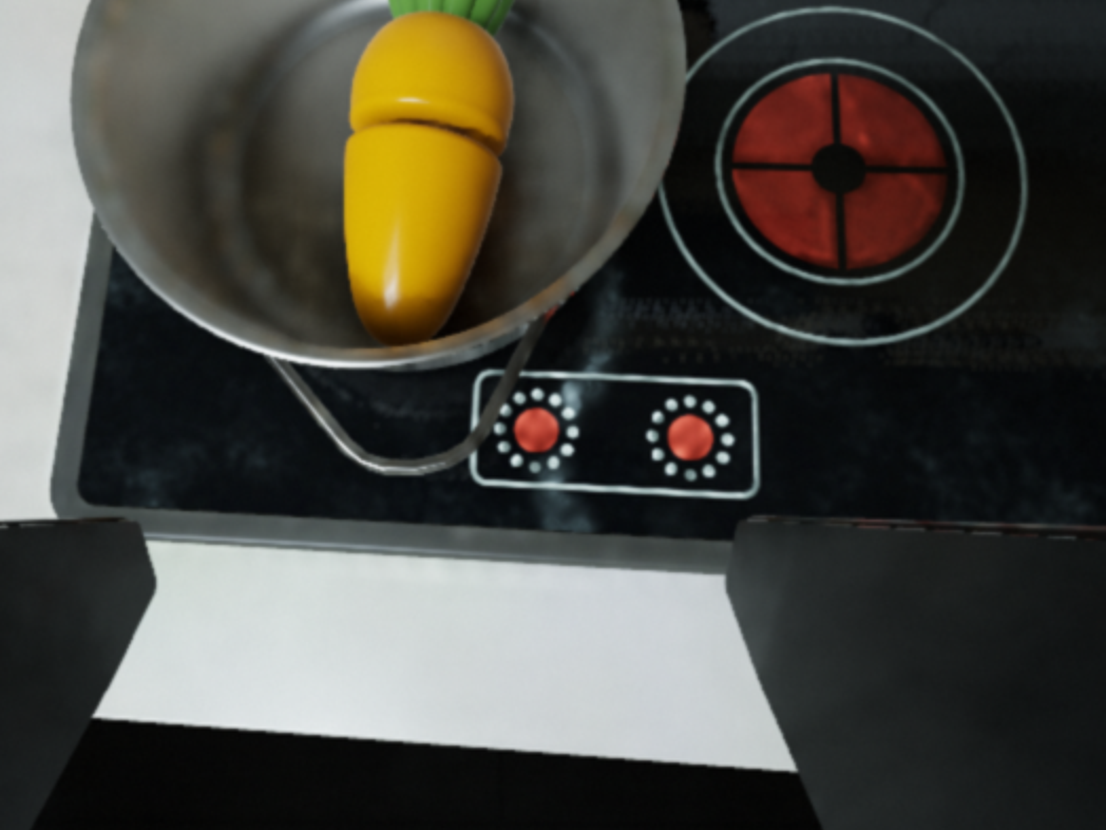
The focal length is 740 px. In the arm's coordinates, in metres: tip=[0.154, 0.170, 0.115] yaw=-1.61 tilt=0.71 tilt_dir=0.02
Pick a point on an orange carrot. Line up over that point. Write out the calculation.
Orange carrot: at (412, 117)
Spot straight below the gripper: (479, 518)
Offset right in the picture ≈ -0.012 m
Offset up in the picture ≈ 0.087 m
Picture right, in the arm's axes = (cos(yaw), sin(yaw)) = (cos(-1.61), sin(-1.61)) = (-0.039, -0.999)
Picture up, in the arm's axes = (-sin(yaw), cos(yaw)) = (0.999, -0.039)
Move = offset right × picture right + offset up × picture up = -0.012 × (-0.039, -0.999) + 0.087 × (0.999, -0.039) = (0.087, 0.009) m
Target = tip + move = (0.154, 0.170) + (0.087, 0.009) = (0.241, 0.179) m
Length of the move = √(0.087² + 0.009²) = 0.087 m
Lined up to begin with (within 0.02 m)? 0.087 ≥ 0.02, so no
